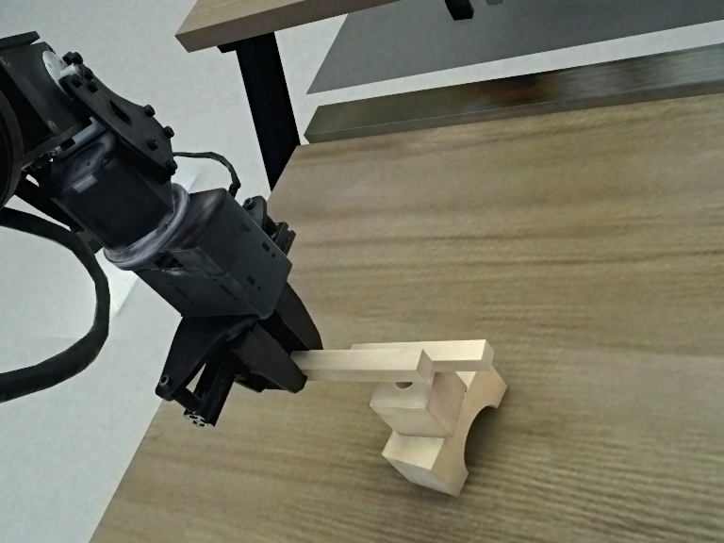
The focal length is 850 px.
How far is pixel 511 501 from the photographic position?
1.274 feet

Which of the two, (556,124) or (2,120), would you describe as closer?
(2,120)

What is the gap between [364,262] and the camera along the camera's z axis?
540mm

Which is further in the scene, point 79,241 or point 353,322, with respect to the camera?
point 353,322

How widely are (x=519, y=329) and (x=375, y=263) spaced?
0.121 metres

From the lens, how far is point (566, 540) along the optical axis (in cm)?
36.4

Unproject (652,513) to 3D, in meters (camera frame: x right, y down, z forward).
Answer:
(0.121, 0.101, 0.353)

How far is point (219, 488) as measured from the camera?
1.586 feet

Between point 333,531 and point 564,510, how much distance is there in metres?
0.120

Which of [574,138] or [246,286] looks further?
[574,138]

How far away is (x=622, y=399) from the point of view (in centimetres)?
39.1

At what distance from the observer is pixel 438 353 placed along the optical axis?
1.204 ft

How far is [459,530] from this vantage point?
39.2 cm

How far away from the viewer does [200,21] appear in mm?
561

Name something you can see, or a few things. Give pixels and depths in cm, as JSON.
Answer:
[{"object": "light wooden block", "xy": [407, 452], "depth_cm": 39.5}]

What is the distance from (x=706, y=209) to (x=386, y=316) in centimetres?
18.5

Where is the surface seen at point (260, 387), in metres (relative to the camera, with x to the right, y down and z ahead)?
(-0.046, 0.053, 0.388)

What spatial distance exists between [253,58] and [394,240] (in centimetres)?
20.0
